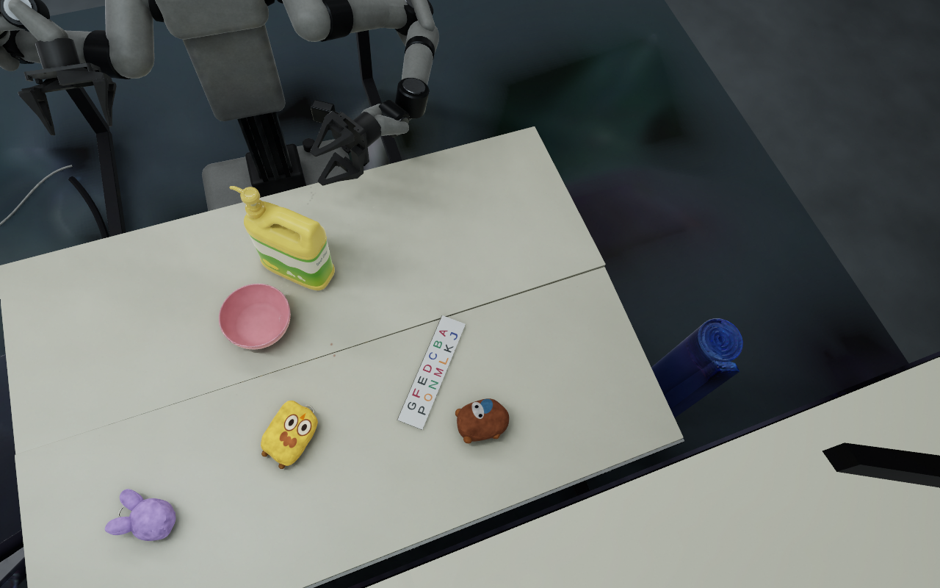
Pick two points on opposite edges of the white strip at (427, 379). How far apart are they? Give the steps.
True span: about 23.0 cm
Edge pixels: (409, 424), (452, 319)
Span in pixels = sqrt((452 - 409)^2 + (424 - 319)^2) = 113 px
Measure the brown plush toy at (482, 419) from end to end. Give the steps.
True span: about 9.8 cm
Edge pixels: (456, 424), (508, 415)
Span in pixels = sqrt((508 - 456)^2 + (424 - 415)^2) = 53 px
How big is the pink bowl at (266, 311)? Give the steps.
True span: about 13.2 cm
Edge pixels: (218, 316), (290, 316)
Span in pixels = 290 - 218 = 72 px
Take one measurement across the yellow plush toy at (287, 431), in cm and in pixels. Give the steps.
True span: about 7.7 cm
Edge pixels: (271, 421), (307, 444)
Span in pixels = sqrt((307 - 271)^2 + (444 - 421)^2) = 43 px
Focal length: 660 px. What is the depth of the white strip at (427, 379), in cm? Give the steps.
Depth = focal length * true span / span in pixels = 660 * 23.0 / 113 = 134.3 cm
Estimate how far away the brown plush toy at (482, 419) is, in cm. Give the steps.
Depth = focal length * true span / span in pixels = 660 * 9.8 / 53 = 122.0 cm
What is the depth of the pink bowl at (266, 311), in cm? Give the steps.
Depth = focal length * true span / span in pixels = 660 * 13.2 / 72 = 121.0 cm
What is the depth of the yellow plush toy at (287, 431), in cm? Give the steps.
Depth = focal length * true span / span in pixels = 660 * 7.7 / 43 = 118.2 cm
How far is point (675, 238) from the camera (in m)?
2.346
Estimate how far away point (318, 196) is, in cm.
143.8
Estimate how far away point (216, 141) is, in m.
2.381
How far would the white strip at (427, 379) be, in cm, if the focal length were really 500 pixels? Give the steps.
Depth = focal length * true span / span in pixels = 500 * 23.0 / 113 = 101.8 cm
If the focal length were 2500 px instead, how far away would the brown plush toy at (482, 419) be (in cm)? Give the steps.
Depth = focal length * true span / span in pixels = 2500 * 9.8 / 53 = 462.3 cm
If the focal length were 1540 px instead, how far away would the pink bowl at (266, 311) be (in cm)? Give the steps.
Depth = focal length * true span / span in pixels = 1540 * 13.2 / 72 = 282.3 cm
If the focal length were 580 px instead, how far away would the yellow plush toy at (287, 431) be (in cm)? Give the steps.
Depth = focal length * true span / span in pixels = 580 * 7.7 / 43 = 103.9 cm
